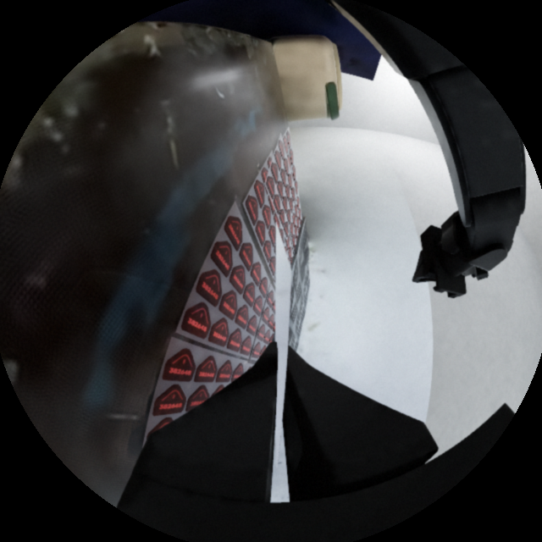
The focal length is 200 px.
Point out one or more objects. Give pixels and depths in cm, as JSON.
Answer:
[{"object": "red sticker sheet", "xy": [233, 306], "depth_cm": 19.2}]

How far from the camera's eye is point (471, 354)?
0.481 m

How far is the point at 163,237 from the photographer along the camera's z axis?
10.0 cm

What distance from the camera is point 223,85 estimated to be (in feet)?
0.368

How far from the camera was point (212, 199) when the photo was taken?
0.141m

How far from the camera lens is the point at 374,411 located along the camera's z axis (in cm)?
2.6

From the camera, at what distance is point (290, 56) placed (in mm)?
237

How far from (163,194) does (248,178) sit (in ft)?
0.389

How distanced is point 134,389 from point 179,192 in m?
0.123

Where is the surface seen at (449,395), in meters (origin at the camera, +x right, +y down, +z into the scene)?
(0.725, 0.504, 0.435)

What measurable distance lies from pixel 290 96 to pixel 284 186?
0.854 ft

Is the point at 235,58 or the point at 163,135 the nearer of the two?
the point at 163,135

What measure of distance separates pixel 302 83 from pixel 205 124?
14.76 inches

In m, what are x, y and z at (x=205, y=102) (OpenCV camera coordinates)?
(-0.049, -0.125, 0.101)

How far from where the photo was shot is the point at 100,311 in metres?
0.064

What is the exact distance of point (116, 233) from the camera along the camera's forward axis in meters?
0.070

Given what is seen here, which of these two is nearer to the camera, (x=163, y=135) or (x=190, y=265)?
(x=163, y=135)

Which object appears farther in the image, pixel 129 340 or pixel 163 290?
pixel 163 290
